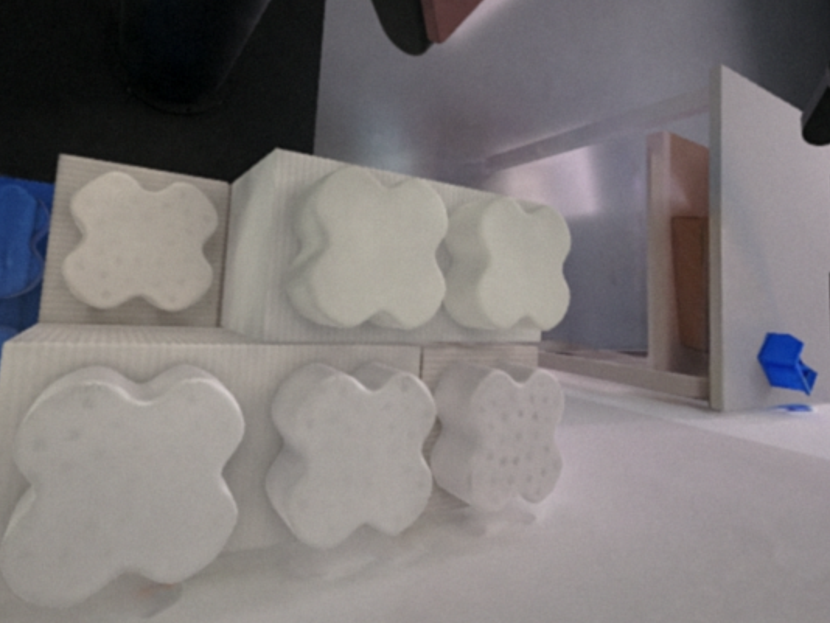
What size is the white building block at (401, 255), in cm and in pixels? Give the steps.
Physical size ≈ 31.7 cm
Edges: (228, 242), (562, 268)
Size in the image = √((562 − 228)² + (268 − 242)²) = 335 px
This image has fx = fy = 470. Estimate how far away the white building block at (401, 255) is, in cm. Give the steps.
Depth = focal length × physical size / size in the image = 470 × 31.7 / 335 = 44.5 cm
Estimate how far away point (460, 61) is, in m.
1.655
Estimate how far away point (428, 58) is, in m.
1.584
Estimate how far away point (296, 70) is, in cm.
91.9
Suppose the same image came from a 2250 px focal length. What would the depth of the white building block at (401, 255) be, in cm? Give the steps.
Depth = focal length × physical size / size in the image = 2250 × 31.7 / 335 = 212.9 cm
